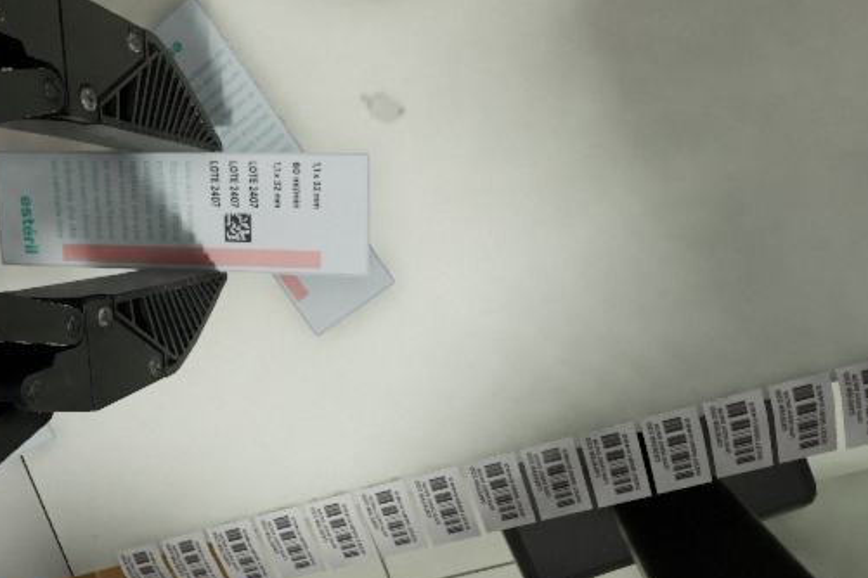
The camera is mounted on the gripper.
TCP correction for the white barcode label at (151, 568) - 4.4 cm to the left, then 15.3 cm down
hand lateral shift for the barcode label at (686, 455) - 17.4 cm to the right
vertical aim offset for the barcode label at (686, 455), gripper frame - 9.0 cm down
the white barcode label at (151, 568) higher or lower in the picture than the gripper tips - lower
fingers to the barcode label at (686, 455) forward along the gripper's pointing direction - 3.5 cm
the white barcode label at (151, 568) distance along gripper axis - 3.4 cm
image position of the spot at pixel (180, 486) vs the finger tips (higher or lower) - lower
